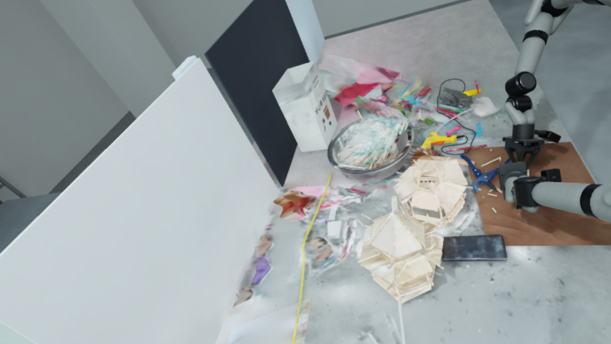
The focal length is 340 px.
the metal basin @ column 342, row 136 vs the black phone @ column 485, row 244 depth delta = 18.6 inches
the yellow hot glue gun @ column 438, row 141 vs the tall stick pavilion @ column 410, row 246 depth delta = 18.2 inches
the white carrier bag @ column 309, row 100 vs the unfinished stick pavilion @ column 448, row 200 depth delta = 16.3 inches
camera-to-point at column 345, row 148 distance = 54.1 inches
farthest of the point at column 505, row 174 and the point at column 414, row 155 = the point at column 414, row 155
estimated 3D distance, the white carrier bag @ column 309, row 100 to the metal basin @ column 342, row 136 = 8.0 inches
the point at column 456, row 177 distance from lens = 39.5 inches
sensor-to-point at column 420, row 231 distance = 33.0 inches
